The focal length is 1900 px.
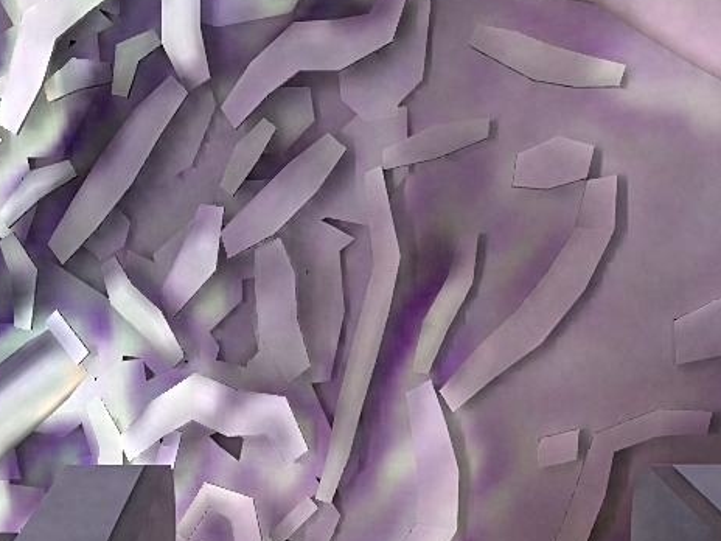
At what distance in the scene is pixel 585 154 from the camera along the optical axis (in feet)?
0.690

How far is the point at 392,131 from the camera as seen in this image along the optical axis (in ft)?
0.750

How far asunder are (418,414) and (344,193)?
2.9 cm

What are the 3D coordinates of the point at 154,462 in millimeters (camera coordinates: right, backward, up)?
(-27, -244, -25)

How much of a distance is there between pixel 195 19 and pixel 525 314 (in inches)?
2.26

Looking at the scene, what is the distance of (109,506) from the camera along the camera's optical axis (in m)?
0.109

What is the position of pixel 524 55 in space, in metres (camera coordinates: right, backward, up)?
(0.018, -0.215, 0.024)

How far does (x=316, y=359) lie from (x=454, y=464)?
2.5 centimetres

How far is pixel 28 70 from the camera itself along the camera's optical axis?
0.243 m

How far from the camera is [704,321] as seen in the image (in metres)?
0.198

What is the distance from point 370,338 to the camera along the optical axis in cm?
23.1

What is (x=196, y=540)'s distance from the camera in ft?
0.817

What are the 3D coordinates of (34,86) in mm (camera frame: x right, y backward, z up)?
(-42, -243, 24)

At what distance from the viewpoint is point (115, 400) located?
25.2 cm

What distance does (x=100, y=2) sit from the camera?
24.0cm

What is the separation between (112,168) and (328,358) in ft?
0.120
